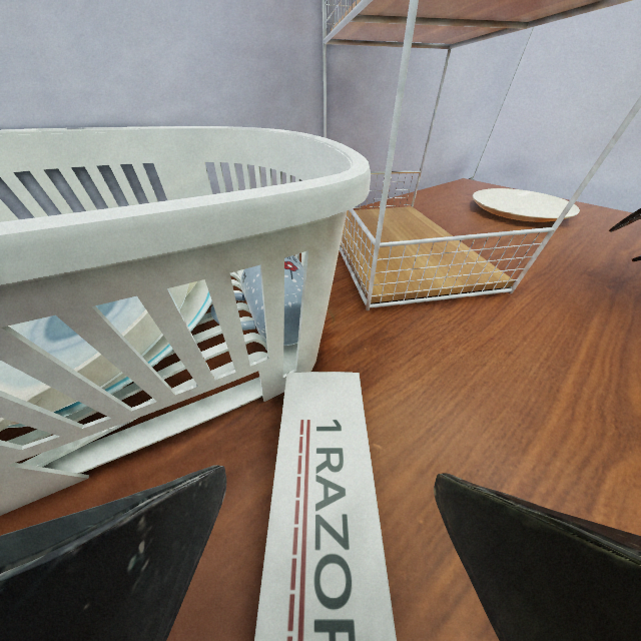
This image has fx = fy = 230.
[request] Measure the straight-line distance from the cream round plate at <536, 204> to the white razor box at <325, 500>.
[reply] 74.6 cm
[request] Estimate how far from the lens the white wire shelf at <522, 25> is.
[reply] 23.7 cm
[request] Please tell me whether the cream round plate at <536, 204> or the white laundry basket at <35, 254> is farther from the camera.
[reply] the cream round plate
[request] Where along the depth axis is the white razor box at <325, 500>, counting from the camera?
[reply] 11.9 cm
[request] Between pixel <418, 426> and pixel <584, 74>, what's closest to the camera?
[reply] pixel <418, 426>
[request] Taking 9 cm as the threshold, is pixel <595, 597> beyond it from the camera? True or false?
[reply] false
